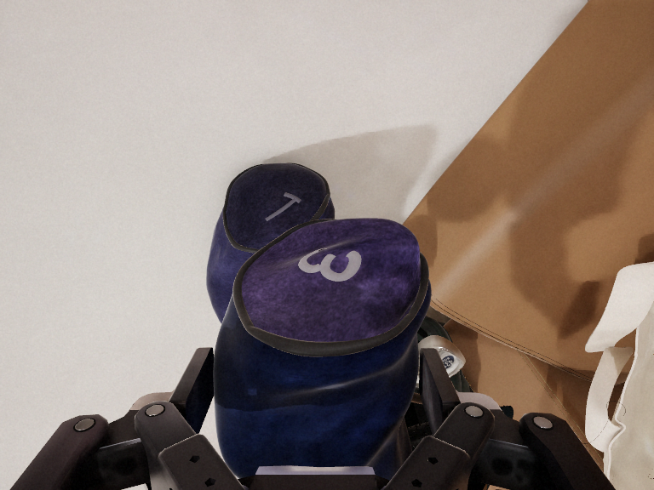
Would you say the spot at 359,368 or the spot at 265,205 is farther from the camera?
the spot at 265,205

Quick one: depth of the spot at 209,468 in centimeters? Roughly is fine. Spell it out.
ten centimetres

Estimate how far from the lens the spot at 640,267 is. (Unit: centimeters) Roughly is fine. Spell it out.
thirty-nine centimetres

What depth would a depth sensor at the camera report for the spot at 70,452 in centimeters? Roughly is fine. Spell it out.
twelve centimetres

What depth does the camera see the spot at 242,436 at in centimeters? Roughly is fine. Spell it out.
sixteen centimetres

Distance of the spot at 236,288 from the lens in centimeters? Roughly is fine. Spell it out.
eighteen centimetres

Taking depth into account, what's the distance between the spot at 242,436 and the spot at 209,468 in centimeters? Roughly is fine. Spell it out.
six centimetres

